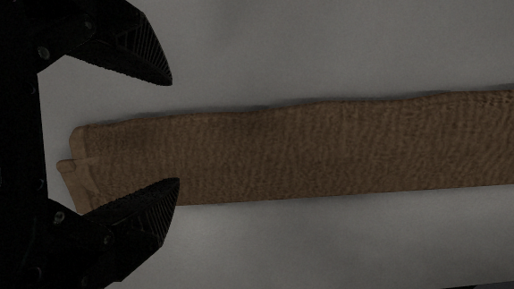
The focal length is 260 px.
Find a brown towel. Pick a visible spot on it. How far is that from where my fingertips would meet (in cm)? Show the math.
Where the fingertips would meet: at (172, 131), depth ≈ 19.7 cm
Brown towel: at (432, 159), depth ≈ 22.5 cm
Forward = object depth − fingertip depth = 22.5 − 19.7 = 2.8 cm
Right of the fingertips ≈ 20.7 cm
Down from the fingertips ≈ 2.3 cm
Total distance = √(forward² + right² + down²) = √(2.8² + 20.7² + 2.3²) = 21.0 cm
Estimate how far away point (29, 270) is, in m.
0.064
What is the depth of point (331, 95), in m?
0.233
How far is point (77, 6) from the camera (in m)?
0.098
